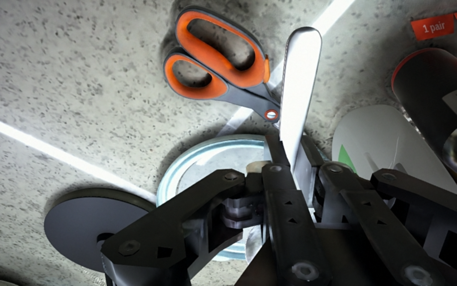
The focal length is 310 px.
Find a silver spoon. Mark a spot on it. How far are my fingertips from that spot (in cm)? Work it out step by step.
Where the fingertips would meet: at (285, 151), depth ≈ 17.0 cm
Silver spoon: at (293, 89), depth ≈ 13.7 cm
Ahead = object depth - fingertip depth = 13.7 - 17.0 = -3.3 cm
Right of the fingertips ≈ -0.2 cm
Down from the fingertips ≈ -2.8 cm
Straight-line distance = √(ahead² + right² + down²) = √((-3.3)² + (-0.2)² + (-2.8)²) = 4.3 cm
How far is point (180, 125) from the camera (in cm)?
28.5
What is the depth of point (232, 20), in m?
0.217
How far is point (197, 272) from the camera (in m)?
0.109
